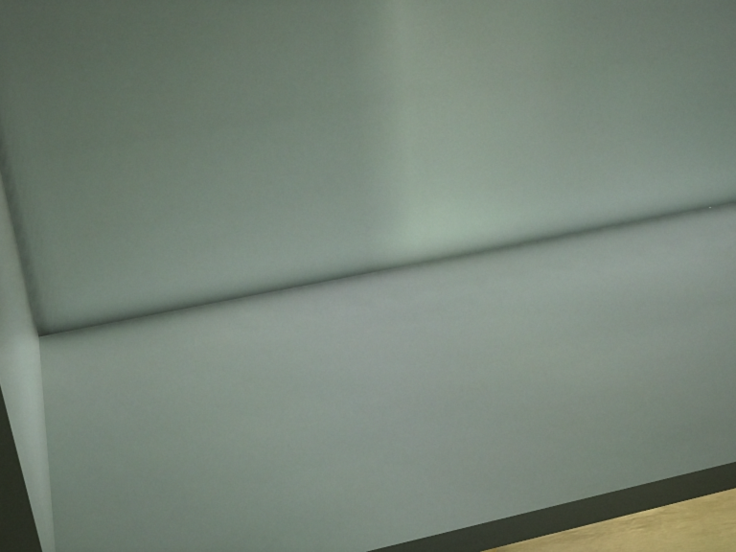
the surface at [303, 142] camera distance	83.2 cm
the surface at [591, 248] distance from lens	89.5 cm
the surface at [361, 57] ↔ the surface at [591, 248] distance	21.8 cm
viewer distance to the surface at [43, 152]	79.1 cm
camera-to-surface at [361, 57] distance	81.7 cm
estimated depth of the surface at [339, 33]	80.5 cm
